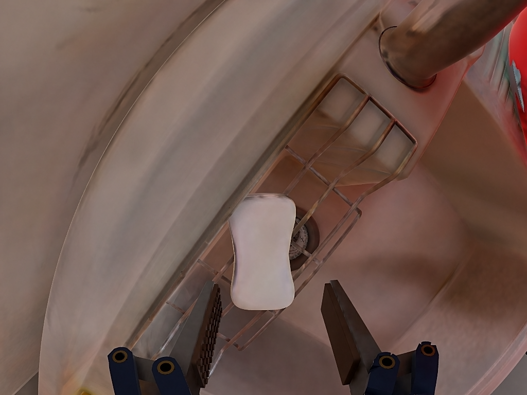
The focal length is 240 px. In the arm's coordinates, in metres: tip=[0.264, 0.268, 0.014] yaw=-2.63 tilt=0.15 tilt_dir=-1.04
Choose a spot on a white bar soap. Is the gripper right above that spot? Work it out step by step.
White bar soap: at (261, 246)
Going straight down, the gripper lands at: (270, 267)
Error right in the picture ≈ -0.007 m
Error up in the picture ≈ 0.016 m
Picture right, in the arm's axes = (cos(yaw), sin(yaw)) = (cos(-2.63), sin(-2.63)) = (-0.872, -0.490)
Picture up, in the arm's axes = (-sin(yaw), cos(yaw)) = (0.490, -0.872)
Move = error right · picture right + error up · picture up = -0.007 · (-0.872, -0.490) + 0.016 · (0.490, -0.872) = (0.014, -0.011) m
Goal = tip + move = (0.264, 0.268) + (0.014, -0.011) = (0.278, 0.257) m
Length of the move = √(0.014² + (-0.011)²) = 0.018 m
Lined up (within 0.02 m)? 0.018 < 0.02, so yes
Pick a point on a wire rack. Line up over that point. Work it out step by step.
Wire rack: at (265, 165)
Going straight down, the gripper lands at: (270, 267)
Error right in the picture ≈ -0.004 m
Error up in the picture ≈ 0.071 m
Picture right, in the arm's axes = (cos(yaw), sin(yaw)) = (cos(-2.63), sin(-2.63)) = (-0.872, -0.490)
Picture up, in the arm's axes = (-sin(yaw), cos(yaw)) = (0.490, -0.872)
Move = error right · picture right + error up · picture up = -0.004 · (-0.872, -0.490) + 0.071 · (0.490, -0.872) = (0.038, -0.060) m
Goal = tip + move = (0.264, 0.268) + (0.038, -0.060) = (0.302, 0.208) m
Length of the move = √(0.038² + (-0.060)²) = 0.071 m
Lined up already (within 0.02 m)? 0.071 ≥ 0.02, so no
